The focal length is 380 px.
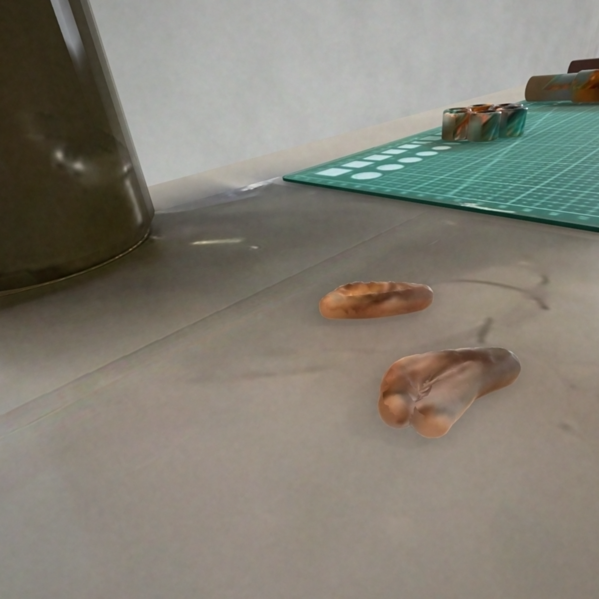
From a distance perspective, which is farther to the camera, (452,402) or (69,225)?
(69,225)

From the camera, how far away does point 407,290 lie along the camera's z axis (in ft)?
0.36

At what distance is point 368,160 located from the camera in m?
0.28

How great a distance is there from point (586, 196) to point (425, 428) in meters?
0.16

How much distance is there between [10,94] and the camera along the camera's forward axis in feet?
0.42

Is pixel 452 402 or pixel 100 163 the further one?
pixel 100 163

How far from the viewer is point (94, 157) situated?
0.508ft

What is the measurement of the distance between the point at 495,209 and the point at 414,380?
12.5cm

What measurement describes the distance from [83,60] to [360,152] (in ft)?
0.69

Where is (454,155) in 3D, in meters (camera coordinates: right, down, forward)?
(0.108, -0.101, 0.268)

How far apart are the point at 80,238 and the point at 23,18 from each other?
0.07 meters

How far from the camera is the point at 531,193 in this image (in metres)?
0.18

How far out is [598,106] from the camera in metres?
0.37

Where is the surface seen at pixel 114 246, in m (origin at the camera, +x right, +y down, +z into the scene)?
(-0.082, -0.023, 0.170)

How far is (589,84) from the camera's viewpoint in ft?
1.27

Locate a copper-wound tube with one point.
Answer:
[558, 85]

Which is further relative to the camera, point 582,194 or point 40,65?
point 582,194

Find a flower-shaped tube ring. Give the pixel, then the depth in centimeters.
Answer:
(499,120), 28.5 centimeters

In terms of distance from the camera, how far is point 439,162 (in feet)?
0.83
